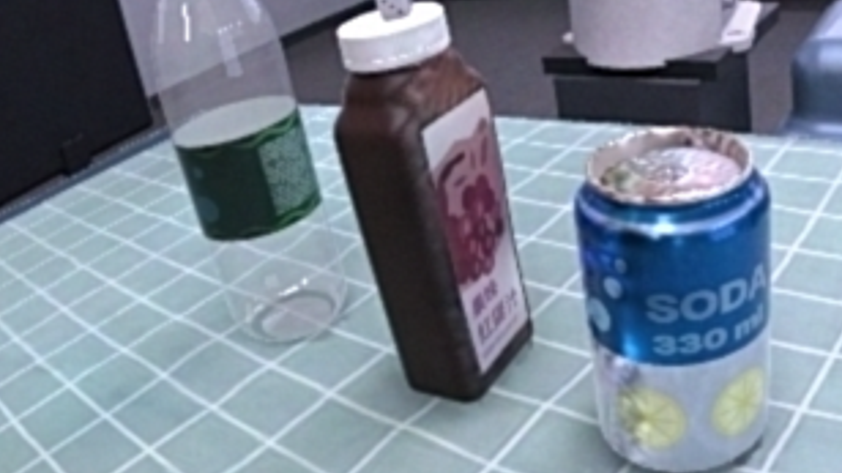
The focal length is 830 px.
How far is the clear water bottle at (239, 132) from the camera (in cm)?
39.3
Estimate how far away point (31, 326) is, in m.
0.463
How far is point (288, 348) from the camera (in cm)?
40.2
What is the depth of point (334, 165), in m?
0.630
